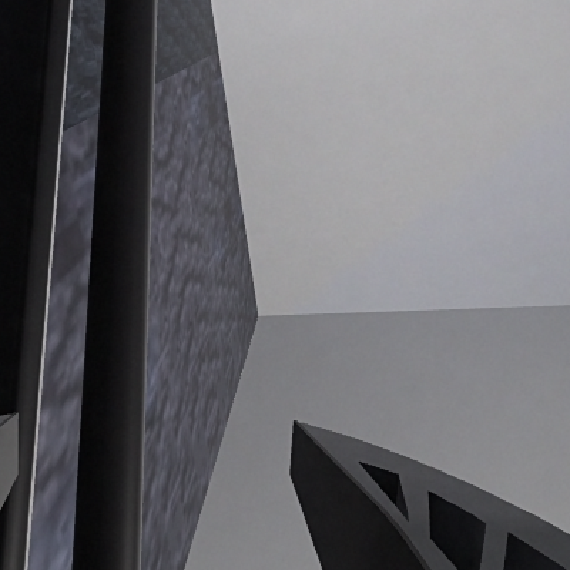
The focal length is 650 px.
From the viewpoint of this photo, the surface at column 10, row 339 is one hundred ninety-eight millimetres away.
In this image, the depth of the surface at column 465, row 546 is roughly eighty-seven millimetres.
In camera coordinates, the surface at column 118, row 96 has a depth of one hundred seventy-eight millimetres.
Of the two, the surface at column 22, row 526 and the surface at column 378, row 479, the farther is the surface at column 22, row 526.
